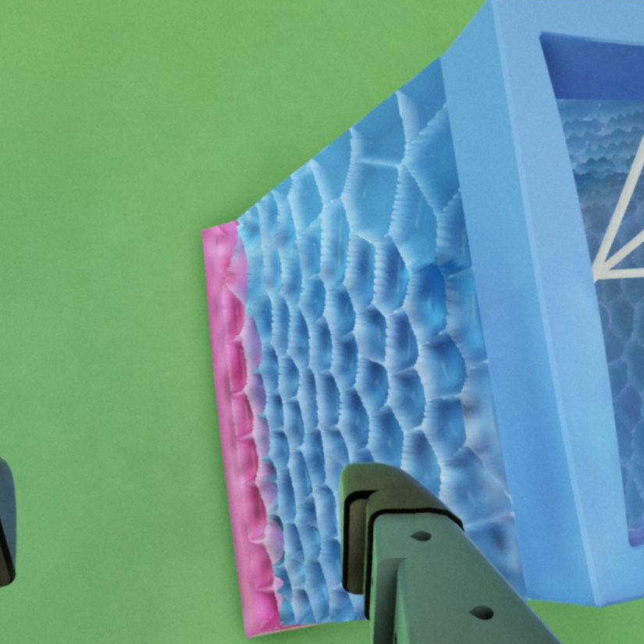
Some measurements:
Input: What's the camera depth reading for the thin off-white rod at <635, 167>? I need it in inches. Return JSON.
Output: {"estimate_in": 7}
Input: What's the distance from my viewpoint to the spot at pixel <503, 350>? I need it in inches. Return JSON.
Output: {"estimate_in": 5}
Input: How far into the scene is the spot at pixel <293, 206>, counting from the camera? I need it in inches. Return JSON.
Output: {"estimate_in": 8}
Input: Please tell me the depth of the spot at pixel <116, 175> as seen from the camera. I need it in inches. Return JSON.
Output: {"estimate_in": 10}
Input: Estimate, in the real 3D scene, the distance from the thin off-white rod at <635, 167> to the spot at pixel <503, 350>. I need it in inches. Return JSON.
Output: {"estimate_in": 3}
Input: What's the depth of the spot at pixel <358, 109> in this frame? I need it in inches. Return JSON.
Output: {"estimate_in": 12}
